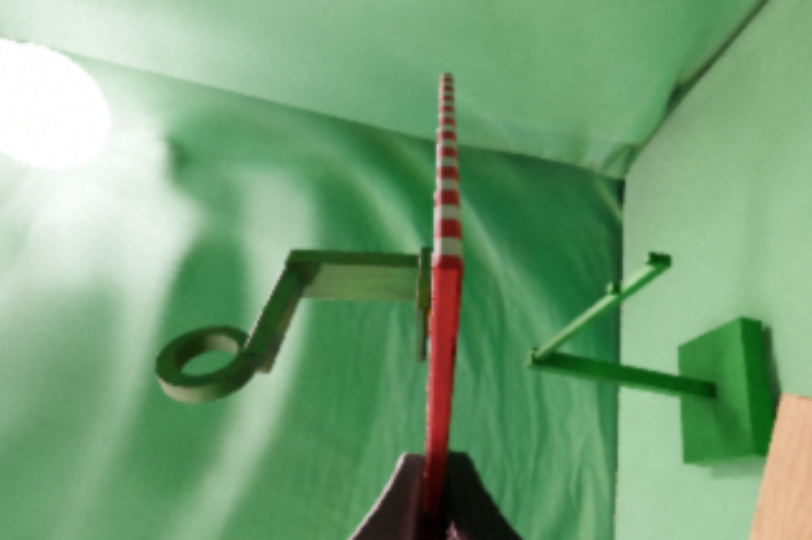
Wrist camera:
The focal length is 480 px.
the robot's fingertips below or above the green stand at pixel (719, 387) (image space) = below
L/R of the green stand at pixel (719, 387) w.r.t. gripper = right
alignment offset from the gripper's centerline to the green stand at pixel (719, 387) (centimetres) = 23.3 to the right, 10.2 down
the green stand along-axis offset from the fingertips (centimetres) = 25.0
